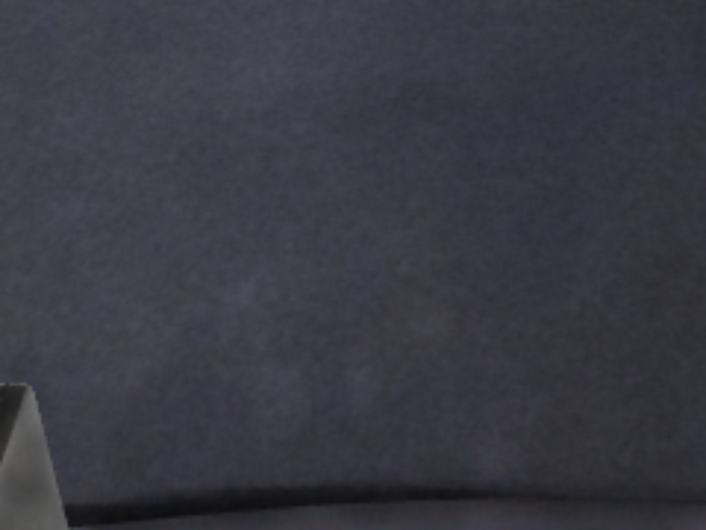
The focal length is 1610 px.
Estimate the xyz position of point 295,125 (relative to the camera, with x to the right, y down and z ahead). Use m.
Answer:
(-0.015, -0.036, 0.413)

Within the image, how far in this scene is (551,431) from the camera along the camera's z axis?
34.5cm

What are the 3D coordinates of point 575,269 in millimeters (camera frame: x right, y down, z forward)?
(51, 1, 369)

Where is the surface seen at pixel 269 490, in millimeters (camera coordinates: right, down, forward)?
(-18, 48, 351)

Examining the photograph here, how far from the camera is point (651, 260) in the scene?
36.6 cm

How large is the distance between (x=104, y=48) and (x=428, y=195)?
0.364 feet

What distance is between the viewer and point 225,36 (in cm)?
43.8

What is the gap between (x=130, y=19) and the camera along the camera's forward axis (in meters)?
0.451

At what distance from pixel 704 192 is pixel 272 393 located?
0.111m

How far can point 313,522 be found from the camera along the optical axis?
0.338 meters

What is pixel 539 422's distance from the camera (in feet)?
1.138

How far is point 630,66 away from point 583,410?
0.101 metres

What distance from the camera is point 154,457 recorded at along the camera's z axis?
1.187 feet

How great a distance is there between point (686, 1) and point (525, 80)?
49 millimetres

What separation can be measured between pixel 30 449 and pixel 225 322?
25.5 cm

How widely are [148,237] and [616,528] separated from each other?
14.1 centimetres

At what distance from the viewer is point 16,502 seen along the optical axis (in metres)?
0.121

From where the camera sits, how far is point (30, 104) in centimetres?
44.0
